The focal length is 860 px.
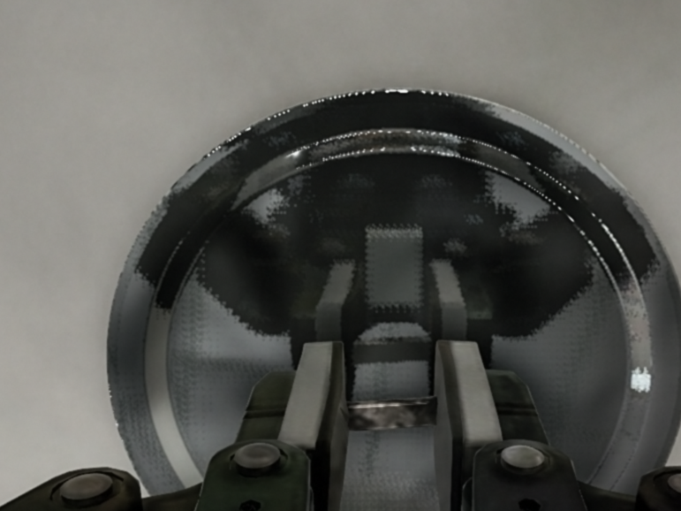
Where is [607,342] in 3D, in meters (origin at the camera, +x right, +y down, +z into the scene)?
(0.047, 0.015, 0.148)

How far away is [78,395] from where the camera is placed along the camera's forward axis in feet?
0.650

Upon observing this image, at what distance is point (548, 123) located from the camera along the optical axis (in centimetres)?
17.2

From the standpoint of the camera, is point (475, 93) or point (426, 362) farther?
point (475, 93)

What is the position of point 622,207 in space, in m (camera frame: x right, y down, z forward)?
(0.046, -0.008, 0.138)

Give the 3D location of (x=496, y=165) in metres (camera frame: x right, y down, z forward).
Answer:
(0.025, -0.015, 0.140)

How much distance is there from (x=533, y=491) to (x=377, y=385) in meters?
0.061

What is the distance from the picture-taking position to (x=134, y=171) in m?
0.182

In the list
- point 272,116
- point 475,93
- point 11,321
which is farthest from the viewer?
point 11,321

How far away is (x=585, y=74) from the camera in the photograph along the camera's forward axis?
16.9cm

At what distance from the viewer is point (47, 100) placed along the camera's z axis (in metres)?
0.179

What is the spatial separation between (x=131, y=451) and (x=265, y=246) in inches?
1.80

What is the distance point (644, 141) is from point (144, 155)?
10.1 centimetres

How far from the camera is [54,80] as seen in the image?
0.178m

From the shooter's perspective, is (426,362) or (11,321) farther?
(11,321)

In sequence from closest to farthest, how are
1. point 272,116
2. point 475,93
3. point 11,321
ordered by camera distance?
point 272,116, point 475,93, point 11,321

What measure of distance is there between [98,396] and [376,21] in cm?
10.3

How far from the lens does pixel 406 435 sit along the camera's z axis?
15.4cm

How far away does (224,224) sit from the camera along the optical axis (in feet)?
0.479

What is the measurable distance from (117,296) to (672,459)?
12.8 centimetres

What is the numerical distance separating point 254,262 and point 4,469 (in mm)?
100

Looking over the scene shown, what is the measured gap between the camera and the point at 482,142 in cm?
13.7
